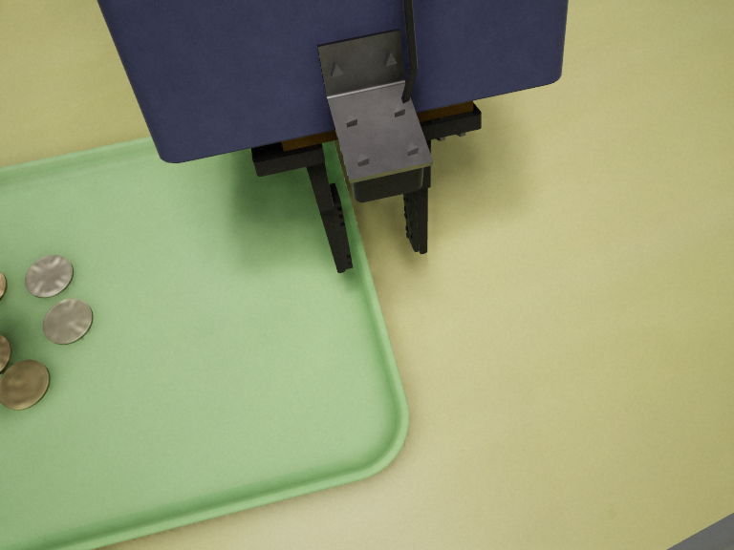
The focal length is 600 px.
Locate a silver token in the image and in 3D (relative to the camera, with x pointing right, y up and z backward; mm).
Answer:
(58, 327), at (-150, -26, -292)

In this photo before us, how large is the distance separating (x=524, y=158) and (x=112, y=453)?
10.05 inches

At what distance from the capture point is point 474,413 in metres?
0.27

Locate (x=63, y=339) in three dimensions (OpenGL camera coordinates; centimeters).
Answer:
(-14.6, -3.1, -28.9)

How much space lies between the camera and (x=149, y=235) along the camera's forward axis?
0.32 m

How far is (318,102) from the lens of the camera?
0.20 m

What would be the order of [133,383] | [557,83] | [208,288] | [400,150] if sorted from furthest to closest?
[557,83]
[208,288]
[133,383]
[400,150]

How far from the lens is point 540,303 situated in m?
0.29

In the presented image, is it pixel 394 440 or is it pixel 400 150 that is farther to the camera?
pixel 394 440

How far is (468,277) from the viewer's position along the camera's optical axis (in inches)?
11.89

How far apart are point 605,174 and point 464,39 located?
0.527 feet

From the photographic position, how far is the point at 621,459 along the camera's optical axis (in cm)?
26.2

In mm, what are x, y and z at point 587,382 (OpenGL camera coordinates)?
(102, -50, -277)

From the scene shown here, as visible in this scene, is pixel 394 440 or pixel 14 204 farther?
pixel 14 204

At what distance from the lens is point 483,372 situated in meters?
0.28

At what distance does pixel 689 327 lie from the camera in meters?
0.29

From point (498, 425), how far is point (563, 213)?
11.9 cm

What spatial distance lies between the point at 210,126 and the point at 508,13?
10.6 cm
